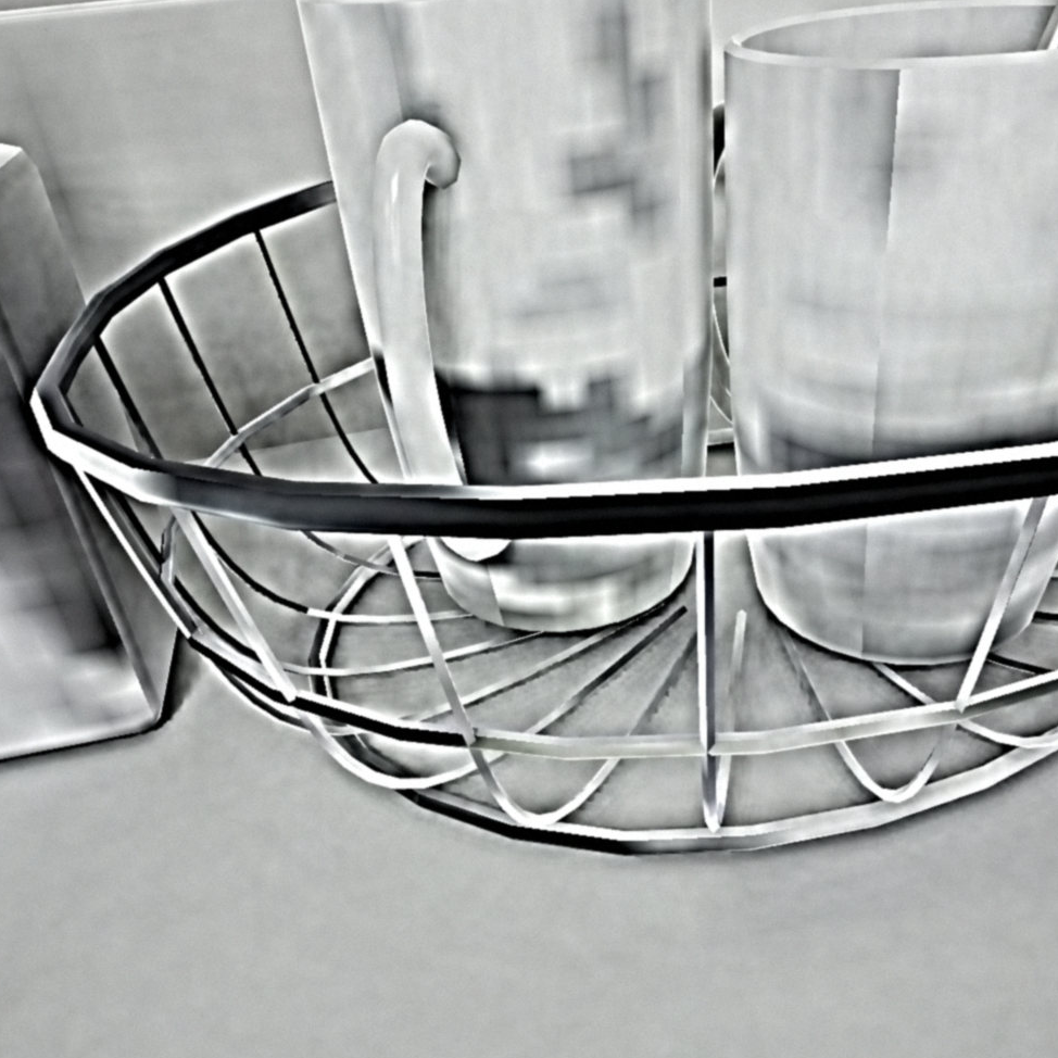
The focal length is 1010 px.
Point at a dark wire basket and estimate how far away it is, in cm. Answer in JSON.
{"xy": [687, 504], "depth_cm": 12.7}
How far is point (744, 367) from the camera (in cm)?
22.6
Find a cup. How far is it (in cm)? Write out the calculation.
Pixel: (482, 284)
Edges: (343, 230), (713, 212)
Size in pixels = √((713 - 343)² + (230 - 212)²) = 370 px
True size ≈ 8.1 cm
Depth = focal length × true size / size in pixels = 1010 × 8.1 / 370 = 22.1 cm
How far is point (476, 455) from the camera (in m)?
0.232
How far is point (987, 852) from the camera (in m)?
0.206
